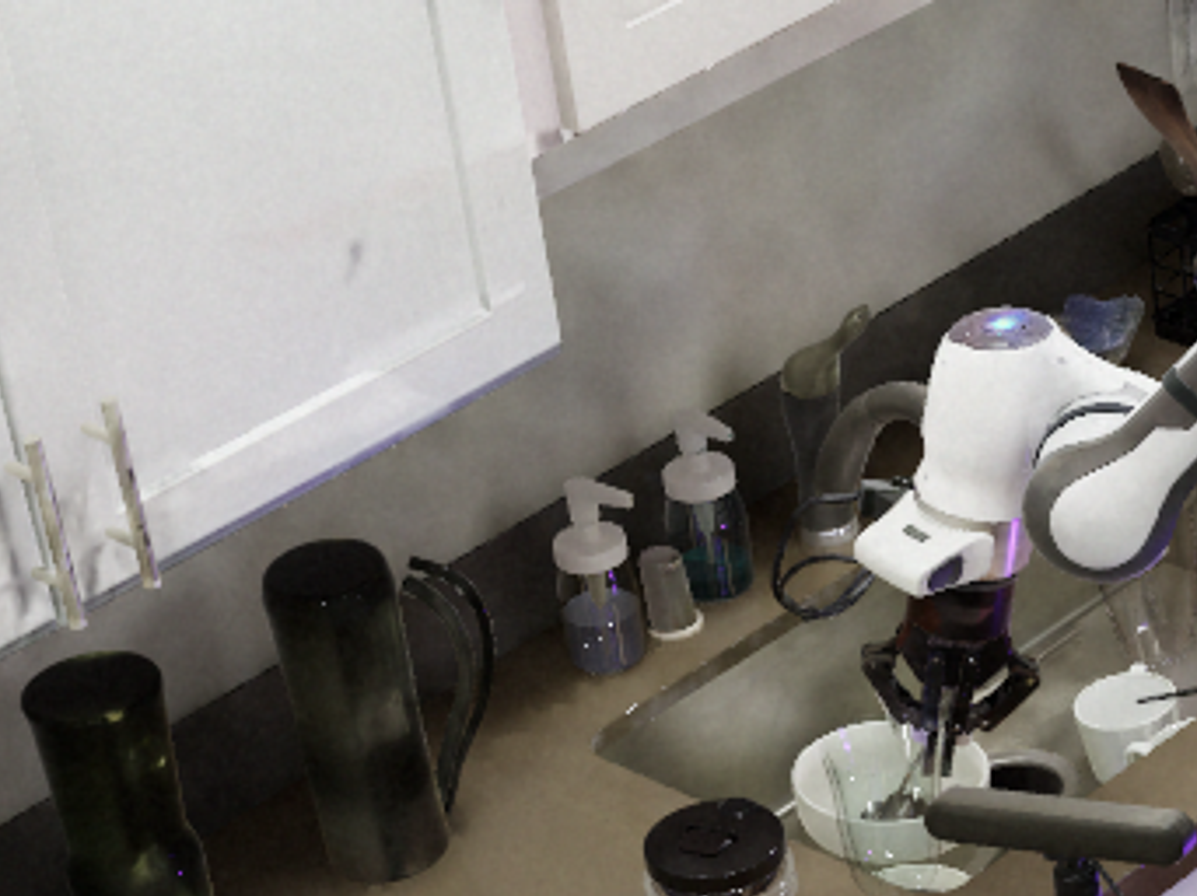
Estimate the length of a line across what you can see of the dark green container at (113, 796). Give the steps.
Actual size ≈ 8.6 cm
Edge pixels: (66, 847), (185, 816)
Size in the image = √((185 - 66)² + (847 - 816)²) = 123 px
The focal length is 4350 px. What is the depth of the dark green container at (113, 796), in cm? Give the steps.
Distance = focal length · actual size / size in the image = 4350 · 8.6 / 123 = 304.1 cm
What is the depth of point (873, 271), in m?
3.794
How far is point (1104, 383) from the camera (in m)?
2.945
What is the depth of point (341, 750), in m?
3.231
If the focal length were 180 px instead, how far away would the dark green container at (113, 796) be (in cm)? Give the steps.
Distance = focal length · actual size / size in the image = 180 · 8.6 / 123 = 12.6 cm
